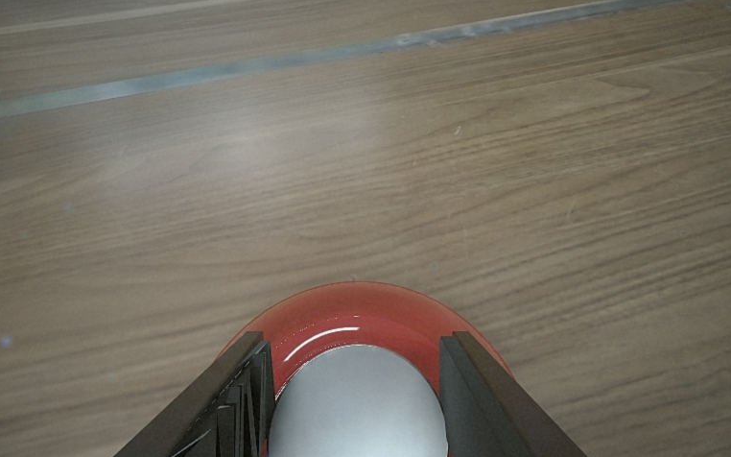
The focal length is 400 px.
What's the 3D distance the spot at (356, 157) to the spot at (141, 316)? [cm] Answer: Between the spot at (356, 157) and the spot at (141, 316), the distance is 15.3 centimeters.
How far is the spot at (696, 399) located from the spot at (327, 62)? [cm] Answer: The segment joining the spot at (696, 399) and the spot at (327, 62) has a length of 30.5 centimeters.
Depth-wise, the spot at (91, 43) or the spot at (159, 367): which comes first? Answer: Of the spot at (159, 367) and the spot at (91, 43), the one nearer the lens is the spot at (159, 367).
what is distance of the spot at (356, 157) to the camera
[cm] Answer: The spot at (356, 157) has a depth from the camera of 26.2 centimeters.
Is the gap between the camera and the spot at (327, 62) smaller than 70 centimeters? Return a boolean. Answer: True
